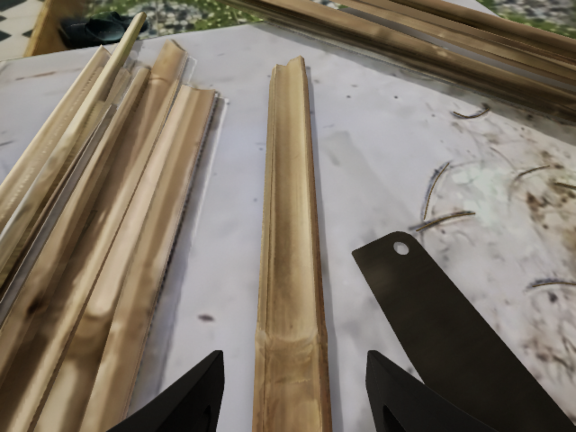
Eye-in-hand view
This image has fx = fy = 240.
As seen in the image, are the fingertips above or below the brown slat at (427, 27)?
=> below
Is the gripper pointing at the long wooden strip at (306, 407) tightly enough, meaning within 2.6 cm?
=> no
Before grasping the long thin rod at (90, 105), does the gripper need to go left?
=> yes
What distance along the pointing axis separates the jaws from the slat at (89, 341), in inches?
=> 1.9 in
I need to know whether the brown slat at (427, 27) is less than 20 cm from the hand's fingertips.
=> no
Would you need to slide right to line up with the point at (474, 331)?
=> yes
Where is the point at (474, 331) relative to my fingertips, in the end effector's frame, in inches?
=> right 4.1 in, down 1.0 in and forward 2.0 in
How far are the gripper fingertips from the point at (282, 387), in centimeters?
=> 6.0 cm
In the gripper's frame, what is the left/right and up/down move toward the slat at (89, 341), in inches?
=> left 4.4 in and down 1.1 in
